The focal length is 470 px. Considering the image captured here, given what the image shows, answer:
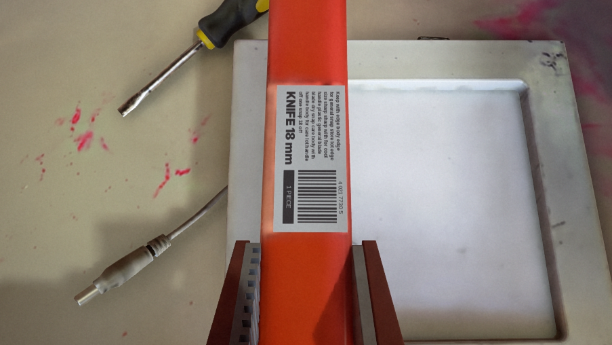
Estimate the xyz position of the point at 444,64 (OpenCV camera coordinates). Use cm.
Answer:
(6.9, -5.4, 23.3)

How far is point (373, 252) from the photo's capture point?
4.92 inches

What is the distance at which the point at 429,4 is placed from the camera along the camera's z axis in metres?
0.27

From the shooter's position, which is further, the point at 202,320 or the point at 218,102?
the point at 218,102

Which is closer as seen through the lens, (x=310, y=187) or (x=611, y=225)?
(x=310, y=187)

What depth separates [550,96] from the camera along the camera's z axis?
0.23 m

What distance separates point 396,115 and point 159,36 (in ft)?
0.52

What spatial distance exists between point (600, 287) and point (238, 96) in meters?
0.18

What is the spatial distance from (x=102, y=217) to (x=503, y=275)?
0.21 meters

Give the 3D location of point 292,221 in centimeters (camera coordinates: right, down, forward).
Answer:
(-0.4, 1.4, 13.0)

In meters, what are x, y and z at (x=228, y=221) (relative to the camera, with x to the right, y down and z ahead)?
(-0.034, 0.021, 0.208)

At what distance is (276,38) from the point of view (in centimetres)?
14.7

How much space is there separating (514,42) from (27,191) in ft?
0.93

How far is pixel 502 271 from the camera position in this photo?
21.0cm

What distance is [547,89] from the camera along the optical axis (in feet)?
0.76

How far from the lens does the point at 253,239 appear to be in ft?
0.68

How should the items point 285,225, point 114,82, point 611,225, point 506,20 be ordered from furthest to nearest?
point 114,82, point 506,20, point 611,225, point 285,225

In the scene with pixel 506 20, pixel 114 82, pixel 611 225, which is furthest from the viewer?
pixel 114 82

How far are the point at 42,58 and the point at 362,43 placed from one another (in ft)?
0.69

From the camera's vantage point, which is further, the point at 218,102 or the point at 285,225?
the point at 218,102

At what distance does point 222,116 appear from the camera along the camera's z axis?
0.881 feet

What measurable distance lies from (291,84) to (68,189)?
189 millimetres

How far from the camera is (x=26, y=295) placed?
0.843ft
